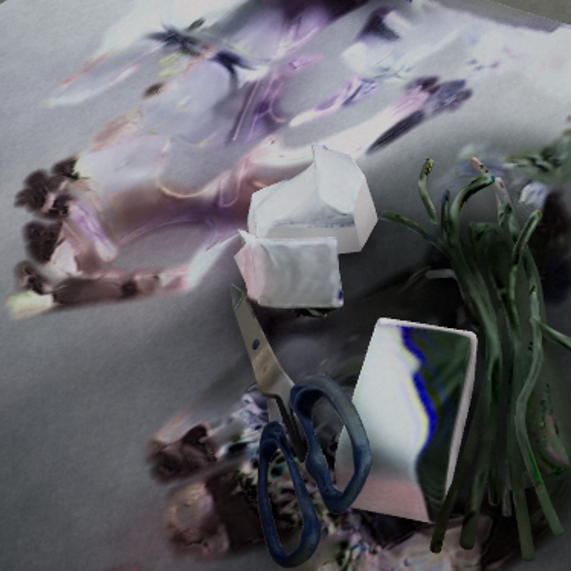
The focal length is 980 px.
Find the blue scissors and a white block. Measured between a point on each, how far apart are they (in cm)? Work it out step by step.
Blue scissors: pixel (303, 393), depth: about 47.8 cm
White block: pixel (280, 269), depth: about 52.2 cm
Difference across the image: about 5.9 cm
Depth difference = 52.2 - 47.8 = 4.4 cm
Distance = sqrt(difference across the image^2 + depth difference^2) = sqrt(5.9^2 + 4.4^2) = 7.4 cm
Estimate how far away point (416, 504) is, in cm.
45.2
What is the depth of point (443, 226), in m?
0.561
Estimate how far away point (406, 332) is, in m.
0.486
